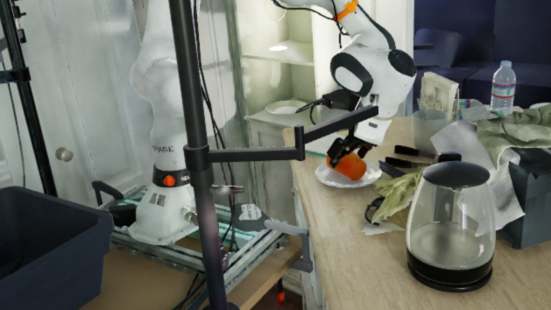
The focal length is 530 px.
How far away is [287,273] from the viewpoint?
2.31 metres

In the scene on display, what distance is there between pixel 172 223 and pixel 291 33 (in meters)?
1.22

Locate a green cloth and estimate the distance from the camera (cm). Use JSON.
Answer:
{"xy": [523, 127], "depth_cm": 95.1}

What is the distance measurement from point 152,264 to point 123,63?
34.85 inches

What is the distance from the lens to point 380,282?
38.55 inches

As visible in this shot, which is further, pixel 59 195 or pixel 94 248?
pixel 59 195

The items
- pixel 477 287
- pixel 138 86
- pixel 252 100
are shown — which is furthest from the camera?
pixel 252 100

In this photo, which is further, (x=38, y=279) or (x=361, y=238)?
(x=361, y=238)

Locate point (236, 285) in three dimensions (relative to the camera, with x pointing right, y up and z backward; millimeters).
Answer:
(-83, -276, -1116)

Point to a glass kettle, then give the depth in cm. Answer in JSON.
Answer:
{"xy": [439, 236], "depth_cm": 90.3}

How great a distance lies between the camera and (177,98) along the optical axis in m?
1.10

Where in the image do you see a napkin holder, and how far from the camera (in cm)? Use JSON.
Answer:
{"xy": [434, 79], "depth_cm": 158.8}

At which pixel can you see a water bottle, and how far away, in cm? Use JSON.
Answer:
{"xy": [500, 89], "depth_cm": 157.2}

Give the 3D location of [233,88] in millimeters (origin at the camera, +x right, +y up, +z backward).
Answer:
(-179, 285, -2252)

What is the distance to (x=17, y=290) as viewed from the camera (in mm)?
908

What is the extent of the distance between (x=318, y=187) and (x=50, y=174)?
648 mm

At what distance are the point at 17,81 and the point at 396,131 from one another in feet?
3.52

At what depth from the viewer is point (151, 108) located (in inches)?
77.71

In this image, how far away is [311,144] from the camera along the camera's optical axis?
1.60 m

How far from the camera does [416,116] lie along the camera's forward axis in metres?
1.50

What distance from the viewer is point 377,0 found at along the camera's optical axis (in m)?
1.90
